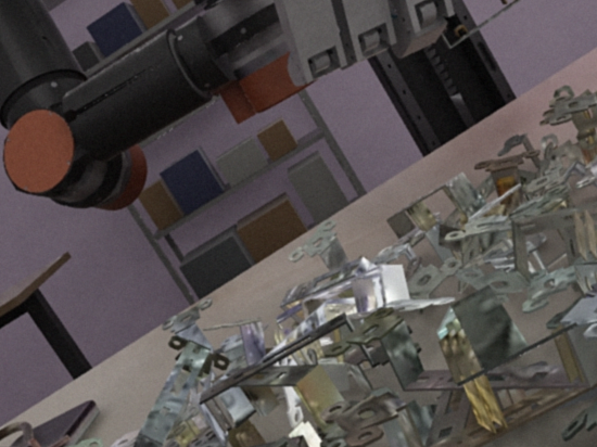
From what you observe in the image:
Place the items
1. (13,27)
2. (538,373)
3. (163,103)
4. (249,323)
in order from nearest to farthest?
1. (538,373)
2. (249,323)
3. (163,103)
4. (13,27)

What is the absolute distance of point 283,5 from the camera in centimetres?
48.8

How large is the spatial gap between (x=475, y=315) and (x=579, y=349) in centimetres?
2.8

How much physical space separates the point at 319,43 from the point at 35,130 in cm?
44.3

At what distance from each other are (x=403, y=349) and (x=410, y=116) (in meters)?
0.937

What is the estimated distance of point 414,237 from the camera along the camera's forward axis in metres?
0.478

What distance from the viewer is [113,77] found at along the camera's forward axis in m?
0.802

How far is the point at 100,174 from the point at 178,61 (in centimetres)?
16.1

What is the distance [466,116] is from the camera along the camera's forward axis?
3.985ft

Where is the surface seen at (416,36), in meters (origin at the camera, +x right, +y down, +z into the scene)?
(0.068, -0.108, 0.519)

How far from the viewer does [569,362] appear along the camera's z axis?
0.247 meters

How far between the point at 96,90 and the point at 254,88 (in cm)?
15.1

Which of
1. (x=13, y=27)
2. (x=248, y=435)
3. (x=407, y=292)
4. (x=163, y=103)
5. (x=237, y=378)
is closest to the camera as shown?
(x=237, y=378)

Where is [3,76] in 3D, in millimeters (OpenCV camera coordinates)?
(-310, -155, 897)

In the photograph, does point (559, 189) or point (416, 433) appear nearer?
point (416, 433)

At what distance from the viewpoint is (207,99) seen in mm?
820

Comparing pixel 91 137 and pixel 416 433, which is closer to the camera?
pixel 416 433

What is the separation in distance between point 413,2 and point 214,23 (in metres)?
0.313

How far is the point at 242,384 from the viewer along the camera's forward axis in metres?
0.328

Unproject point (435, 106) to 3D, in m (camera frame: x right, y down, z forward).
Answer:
(0.189, -0.161, 1.238)

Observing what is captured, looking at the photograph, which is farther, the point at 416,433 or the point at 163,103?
the point at 163,103

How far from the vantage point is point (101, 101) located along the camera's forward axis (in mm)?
802

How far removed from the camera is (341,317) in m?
0.333
